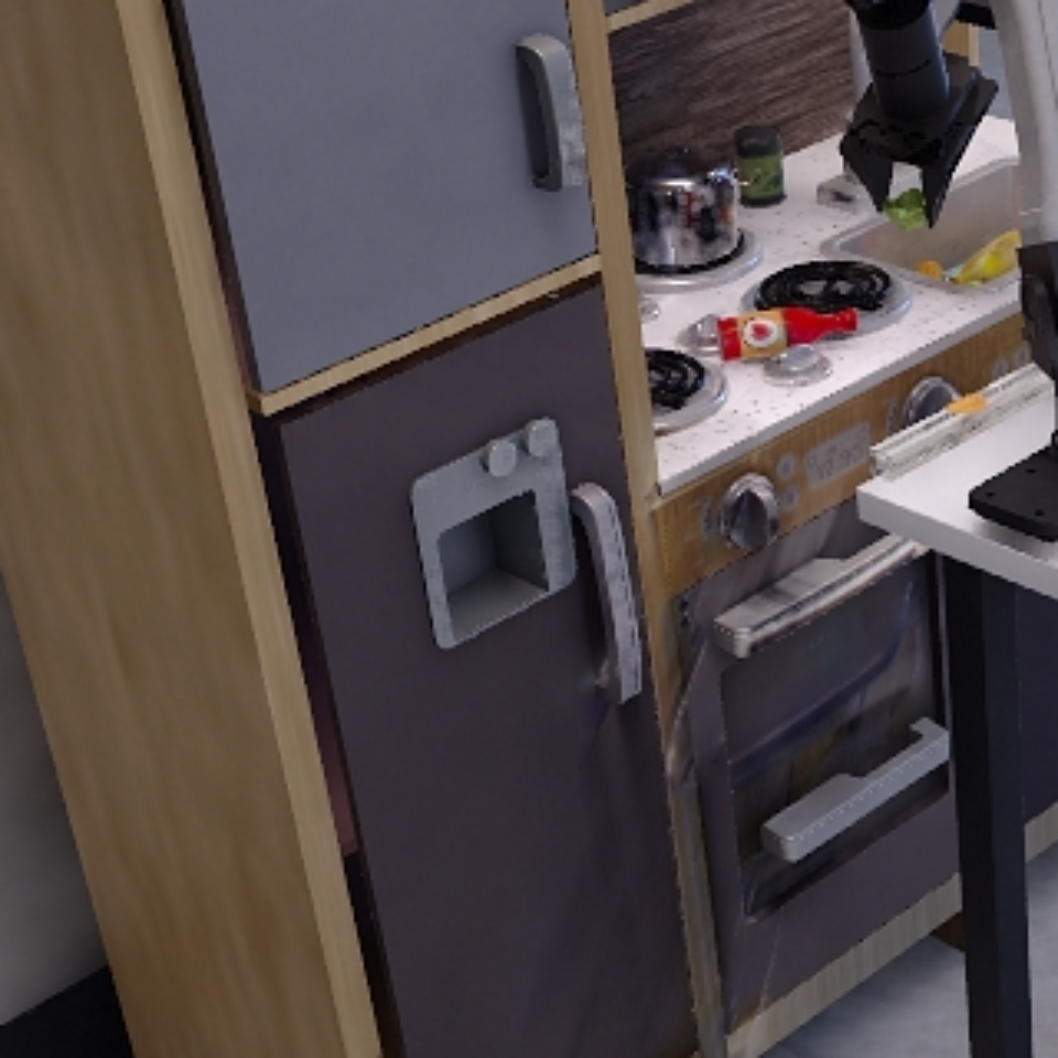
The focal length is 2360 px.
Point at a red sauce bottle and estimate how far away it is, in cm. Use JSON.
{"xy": [755, 342], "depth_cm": 176.3}
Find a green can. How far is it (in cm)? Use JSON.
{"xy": [758, 150], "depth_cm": 203.2}
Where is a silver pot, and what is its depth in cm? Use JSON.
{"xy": [709, 209], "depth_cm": 188.7}
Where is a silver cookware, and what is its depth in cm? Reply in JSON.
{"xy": [649, 170], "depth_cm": 189.2}
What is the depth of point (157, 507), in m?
1.483
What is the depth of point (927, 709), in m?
1.935
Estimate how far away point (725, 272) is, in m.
1.913
